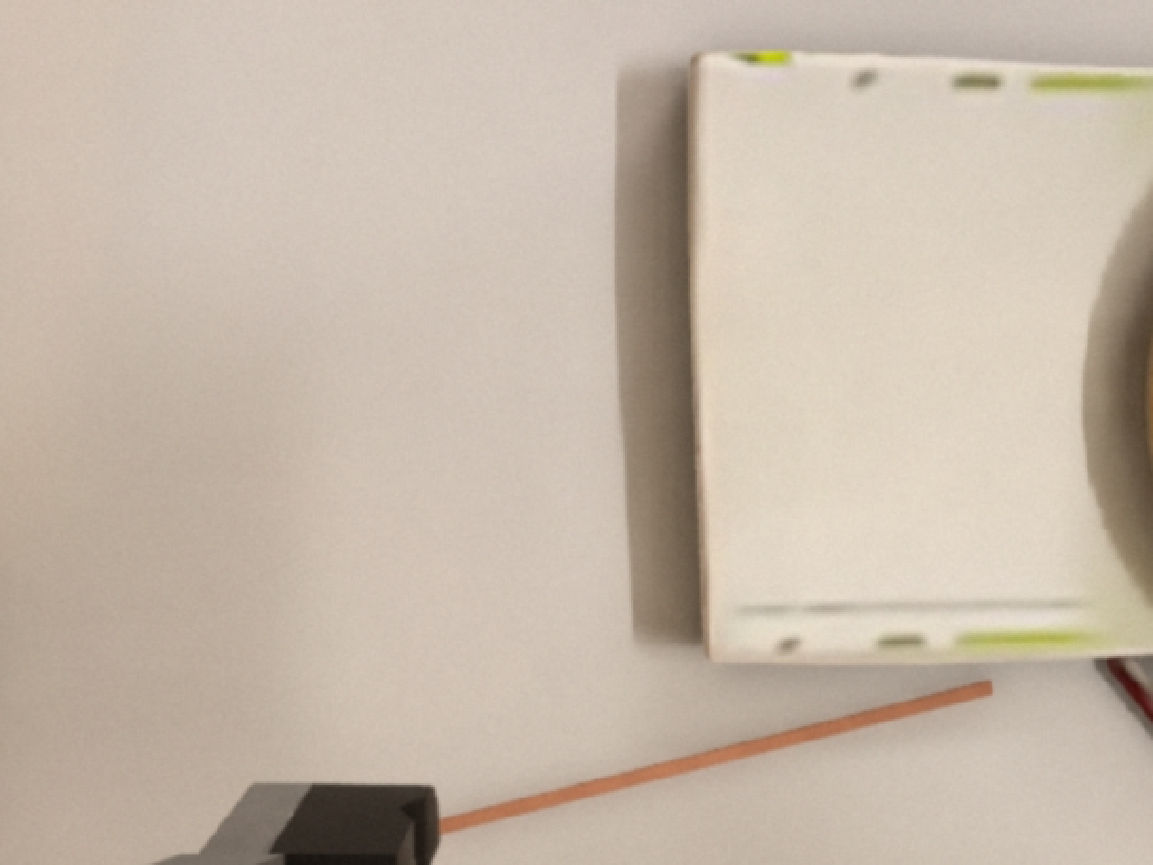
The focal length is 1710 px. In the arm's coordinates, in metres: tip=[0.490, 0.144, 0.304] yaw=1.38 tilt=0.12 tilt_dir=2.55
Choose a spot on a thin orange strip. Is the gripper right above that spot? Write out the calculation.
Thin orange strip: at (933, 702)
Where the gripper would land: (748, 547)
Gap right in the picture ≈ 0.044 m
Gap up in the picture ≈ -0.039 m
Picture right, in the arm's axes = (cos(yaw), sin(yaw)) = (cos(1.38), sin(1.38)) = (0.190, 0.982)
Picture up, in the arm's axes = (-sin(yaw), cos(yaw)) = (-0.982, 0.190)
Move = gap right × picture right + gap up × picture up = 0.044 × (0.190, 0.982) + (-0.039) × (-0.982, 0.190) = (0.047, 0.036) m
New position = tip + move = (0.490, 0.144) + (0.047, 0.036) = (0.537, 0.180) m
Distance to move = √(0.047² + 0.036²) = 0.059 m
Lined up (within 0.02 m)? 0.059 ≥ 0.02, so no
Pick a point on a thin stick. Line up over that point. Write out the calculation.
Thin stick: at (1142, 683)
Where the gripper would land: (748, 547)
Gap right in the picture ≈ 0.091 m
Gap up in the picture ≈ -0.034 m
Picture right, in the arm's axes = (cos(yaw), sin(yaw)) = (cos(1.38), sin(1.38)) = (0.190, 0.982)
Picture up, in the arm's axes = (-sin(yaw), cos(yaw)) = (-0.982, 0.190)
Move = gap right × picture right + gap up × picture up = 0.091 × (0.190, 0.982) + (-0.034) × (-0.982, 0.190) = (0.051, 0.083) m
New position = tip + move = (0.490, 0.144) + (0.051, 0.083) = (0.541, 0.227) m
Distance to move = √(0.051² + 0.083²) = 0.097 m
Already lined up (within 0.02 m)? 0.097 ≥ 0.02, so no
